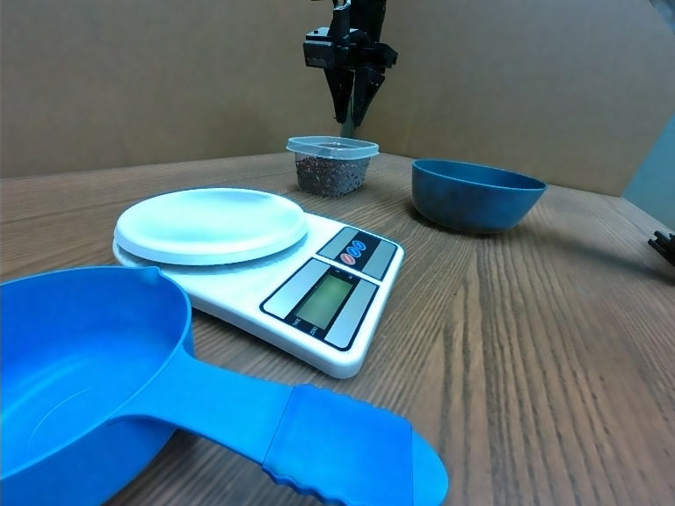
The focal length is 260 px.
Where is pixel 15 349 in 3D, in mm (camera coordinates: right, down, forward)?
(-135, 40, 111)

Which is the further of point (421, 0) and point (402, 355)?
point (421, 0)

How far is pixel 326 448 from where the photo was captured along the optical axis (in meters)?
0.069

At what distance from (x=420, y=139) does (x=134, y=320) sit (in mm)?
917

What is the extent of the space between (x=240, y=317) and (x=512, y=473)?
14.1 centimetres

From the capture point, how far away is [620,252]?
0.338m

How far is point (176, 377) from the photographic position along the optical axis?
80mm

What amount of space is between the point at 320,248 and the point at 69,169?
0.436 meters

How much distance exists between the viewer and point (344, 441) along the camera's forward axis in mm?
71

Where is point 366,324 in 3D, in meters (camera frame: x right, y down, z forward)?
(0.017, 0.042, 0.154)

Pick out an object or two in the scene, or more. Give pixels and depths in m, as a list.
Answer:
- blue bowl (459, 187): 0.300 m
- white scale (332, 299): 0.170 m
- clear plastic container (336, 153): 0.360 m

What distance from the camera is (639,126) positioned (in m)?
0.607

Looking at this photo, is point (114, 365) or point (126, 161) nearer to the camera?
point (114, 365)

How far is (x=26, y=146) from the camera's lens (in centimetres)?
34.9

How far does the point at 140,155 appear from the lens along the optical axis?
1.501 feet

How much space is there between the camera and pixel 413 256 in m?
0.268

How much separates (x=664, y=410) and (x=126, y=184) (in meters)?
0.551
